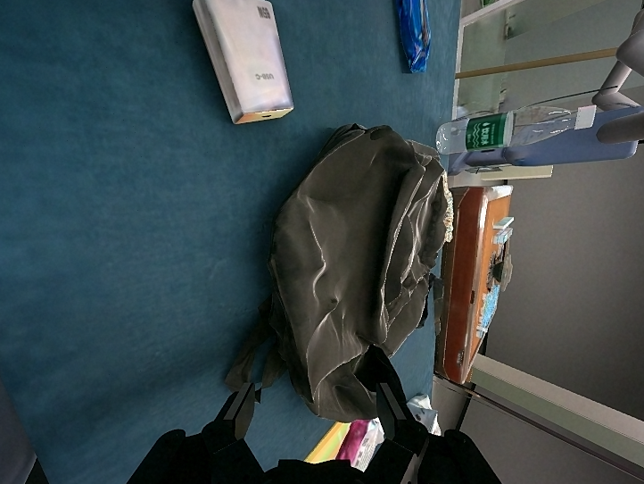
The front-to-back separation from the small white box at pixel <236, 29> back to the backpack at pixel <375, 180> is 9.2 cm.
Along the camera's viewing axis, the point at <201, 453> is 10.3 cm out.
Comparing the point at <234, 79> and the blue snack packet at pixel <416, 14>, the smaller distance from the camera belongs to the point at <234, 79>.
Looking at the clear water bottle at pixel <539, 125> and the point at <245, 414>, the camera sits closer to the point at <245, 414>.
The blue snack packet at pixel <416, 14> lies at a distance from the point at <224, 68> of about 33.0 cm.
